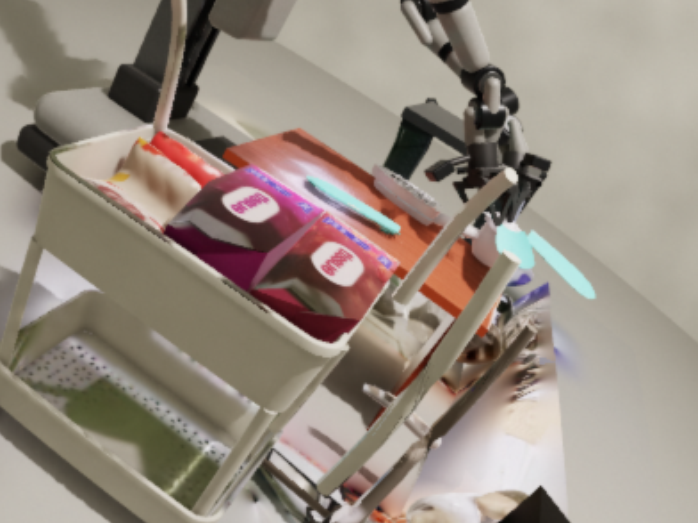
distant one of the red tissue pack near <330, 269>, pixel <173, 490> = pixel <173, 490>
closer to viewer pixel <171, 121> vs pixel <264, 397> = pixel <264, 397>
depth of the white trolley cart near <139, 417> (millimeters) = 930
pixel <203, 386> minus pixel <132, 248> depth (millimeters) = 337
distance camera to pixel <508, 93> (millimeters) = 1359
point-to-point distance the red tissue pack near <330, 269>–the white trolley cart near <139, 417> (millimeters) = 424
